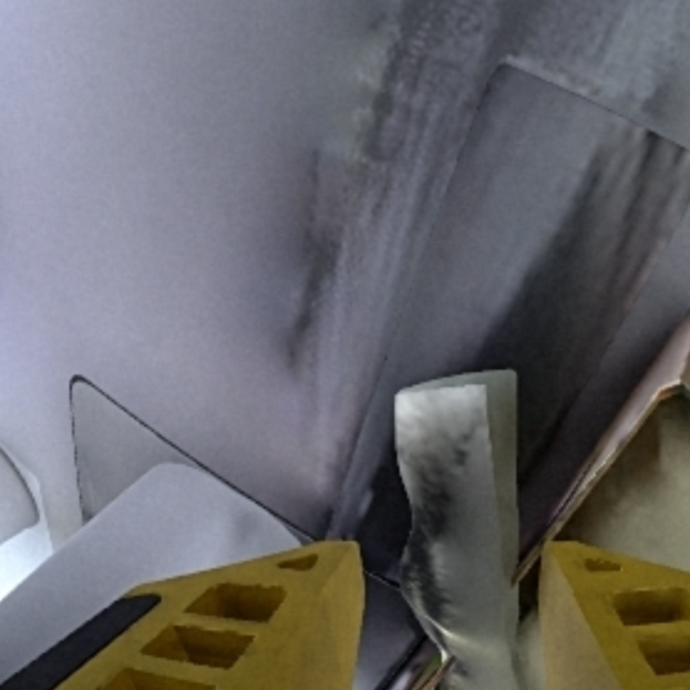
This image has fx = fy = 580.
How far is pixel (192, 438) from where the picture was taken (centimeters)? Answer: 21 centimeters
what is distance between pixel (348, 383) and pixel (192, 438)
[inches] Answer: 3 inches
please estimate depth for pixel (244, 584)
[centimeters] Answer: 7 centimeters
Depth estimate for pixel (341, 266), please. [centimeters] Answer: 15 centimeters
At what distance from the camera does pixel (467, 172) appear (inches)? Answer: 5 inches
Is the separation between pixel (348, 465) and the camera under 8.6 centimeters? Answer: No
